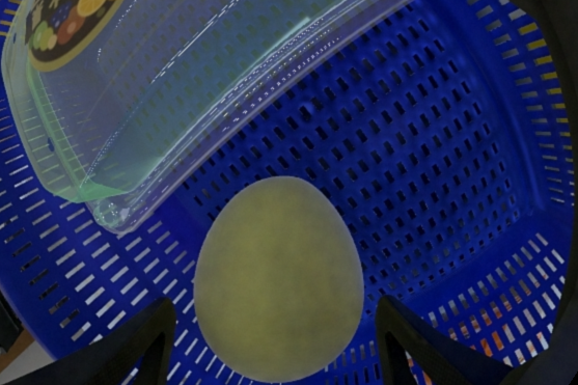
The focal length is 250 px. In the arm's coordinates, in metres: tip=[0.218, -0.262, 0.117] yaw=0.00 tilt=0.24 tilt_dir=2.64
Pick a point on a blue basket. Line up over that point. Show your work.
Blue basket: pixel (446, 6)
Where the gripper would land: (291, 257)
Offset right in the image ≈ 0.075 m
Offset up in the image ≈ 0.137 m
Image right, in the arm's axes = (cos(yaw), sin(yaw)) = (cos(0.00), sin(0.00)) = (1.000, 0.000)
Image up, in the arm's axes = (-sin(yaw), cos(yaw)) = (0.000, 1.000)
Move = offset right * image right + offset up * image up = 0.075 * (1.000, 0.000) + 0.137 * (0.000, 1.000) = (0.075, 0.137) m
New position = tip + move = (0.218, -0.262) + (0.075, 0.137) = (0.293, -0.125) m
Length of the move = sqrt(0.075^2 + 0.137^2) = 0.156 m
Lined up before the move (within 0.02 m)? 0.156 >= 0.02, so no
